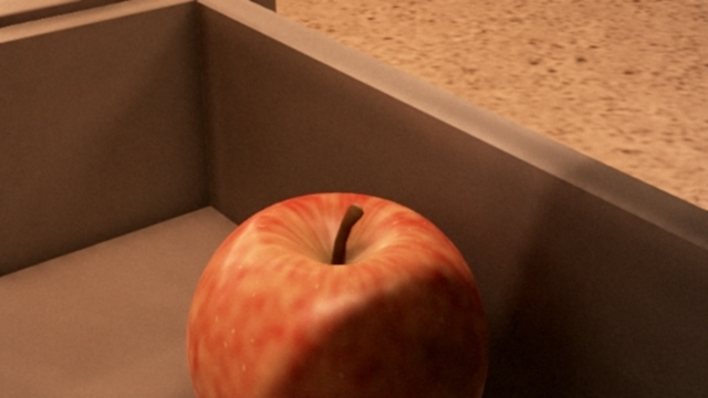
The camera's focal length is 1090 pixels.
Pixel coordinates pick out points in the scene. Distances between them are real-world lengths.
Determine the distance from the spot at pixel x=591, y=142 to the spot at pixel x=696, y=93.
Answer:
12.1in
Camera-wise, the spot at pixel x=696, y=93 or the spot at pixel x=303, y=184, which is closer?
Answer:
the spot at pixel x=303, y=184
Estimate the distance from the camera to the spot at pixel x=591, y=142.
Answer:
70.6in
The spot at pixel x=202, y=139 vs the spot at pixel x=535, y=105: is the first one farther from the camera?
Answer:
no
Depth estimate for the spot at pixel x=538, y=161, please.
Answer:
11.1in
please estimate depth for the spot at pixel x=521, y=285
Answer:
11.7in
